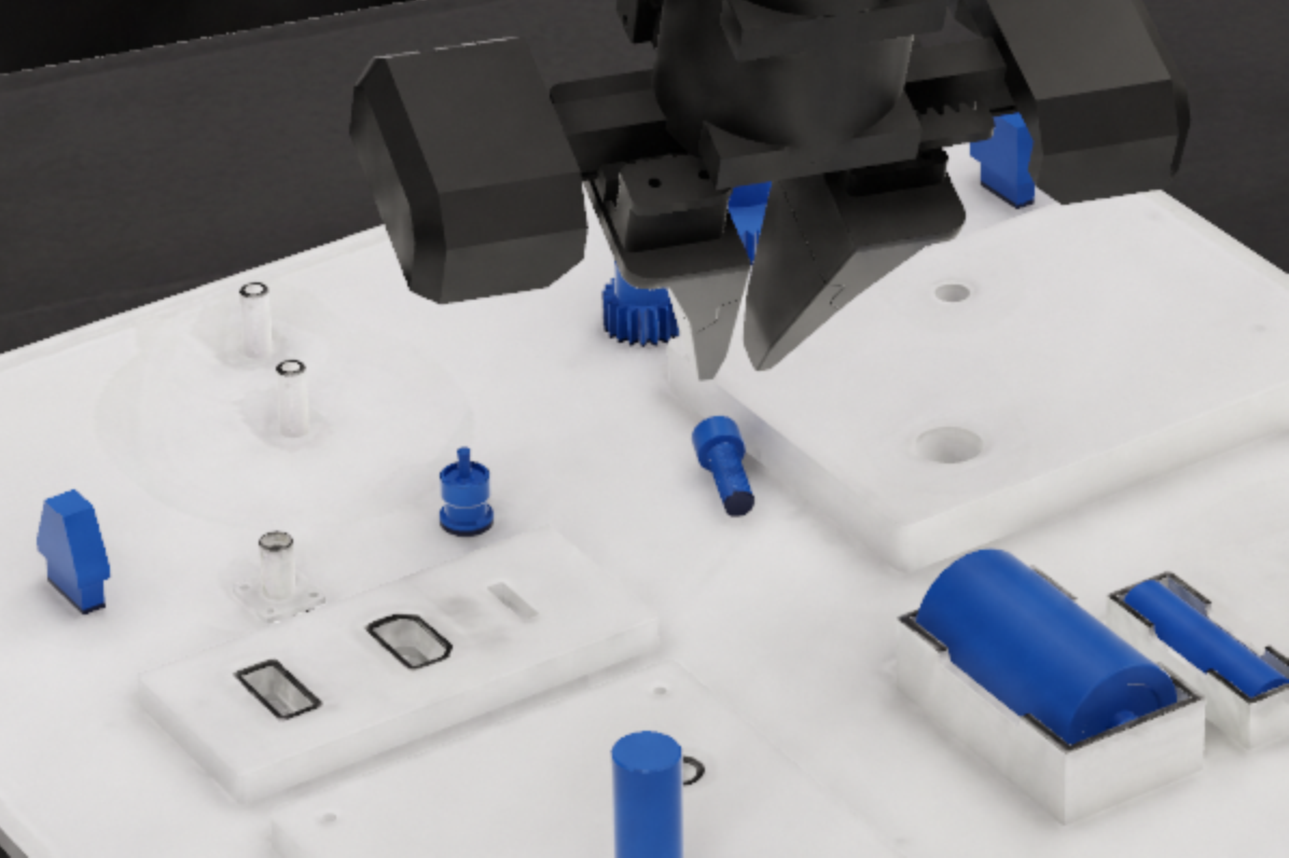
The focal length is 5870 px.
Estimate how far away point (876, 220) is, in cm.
135.4
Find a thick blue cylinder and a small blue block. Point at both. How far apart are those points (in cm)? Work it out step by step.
Thick blue cylinder: pixel (1078, 699), depth ≈ 133.1 cm
Small blue block: pixel (80, 578), depth ≈ 142.7 cm
Gap across the image ≈ 22.9 cm
Depth gap = 142.7 − 133.1 = 9.6 cm
Straight-line distance = √(gap across the image² + depth gap²) = √(22.9² + 9.6²) = 24.8 cm
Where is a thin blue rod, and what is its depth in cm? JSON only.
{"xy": [1223, 658], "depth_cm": 136.7}
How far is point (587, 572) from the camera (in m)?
1.42
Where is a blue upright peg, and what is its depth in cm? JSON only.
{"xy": [634, 783], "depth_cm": 128.2}
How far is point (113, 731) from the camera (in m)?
1.39
